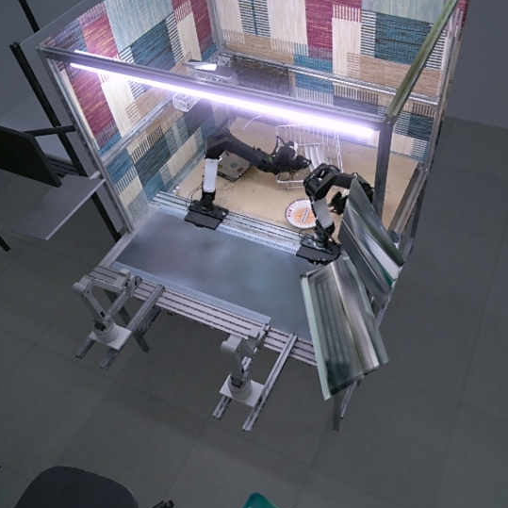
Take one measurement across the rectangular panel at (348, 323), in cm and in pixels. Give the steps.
Actual size ~ 22.0 cm
Opposite edges: (311, 336), (374, 315)
Apparent size = sqrt((374 - 311)**2 + (336 - 315)**2) = 66 px
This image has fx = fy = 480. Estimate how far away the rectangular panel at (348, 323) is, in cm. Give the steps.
Depth = focal length * actual size / apparent size = 480 * 22.0 / 66 = 160.0 cm
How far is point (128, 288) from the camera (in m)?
1.96
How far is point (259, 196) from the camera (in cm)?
246.6
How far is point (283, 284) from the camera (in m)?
2.13
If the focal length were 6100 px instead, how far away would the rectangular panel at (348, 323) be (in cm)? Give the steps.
Depth = focal length * actual size / apparent size = 6100 * 22.0 / 66 = 2033.3 cm
